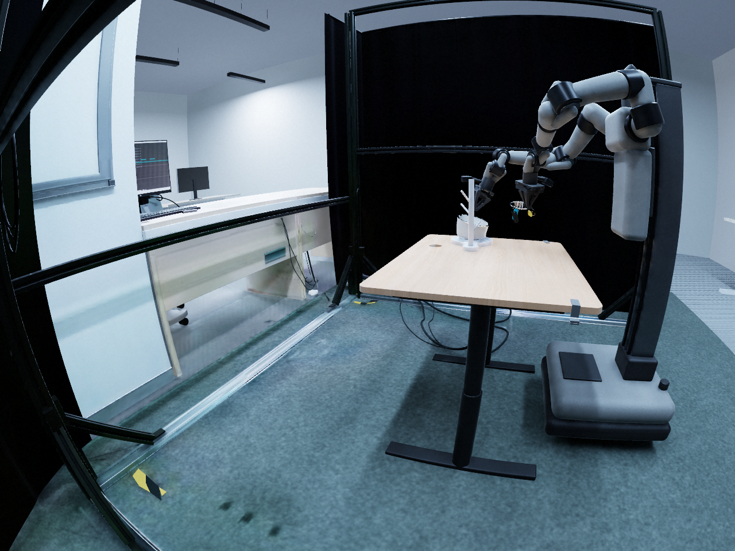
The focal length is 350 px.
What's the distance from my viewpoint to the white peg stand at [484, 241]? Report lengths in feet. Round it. 4 ft.
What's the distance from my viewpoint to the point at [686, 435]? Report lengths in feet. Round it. 3 ft.
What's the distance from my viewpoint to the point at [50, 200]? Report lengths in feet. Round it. 3 ft.
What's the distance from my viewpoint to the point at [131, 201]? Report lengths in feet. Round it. 4 ft.
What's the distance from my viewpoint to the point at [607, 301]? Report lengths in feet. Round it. 7 ft.
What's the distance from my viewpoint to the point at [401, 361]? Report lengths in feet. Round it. 5 ft.
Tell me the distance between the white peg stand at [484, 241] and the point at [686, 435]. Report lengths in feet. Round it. 4 ft.
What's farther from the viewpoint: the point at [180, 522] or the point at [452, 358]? The point at [452, 358].
